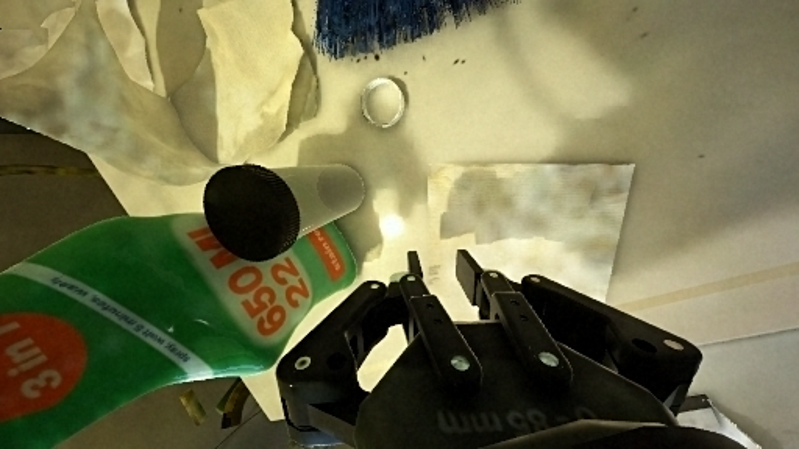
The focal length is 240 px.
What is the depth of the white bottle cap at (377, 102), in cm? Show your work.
True size: about 3.5 cm
Edge pixels: (360, 102), (404, 102)
Size in the image = 404 - 360 = 44 px
Depth = focal length * true size / size in the image = 240 * 3.5 / 44 = 19.1 cm
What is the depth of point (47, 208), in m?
0.439
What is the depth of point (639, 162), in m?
0.161
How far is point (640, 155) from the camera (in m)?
0.159
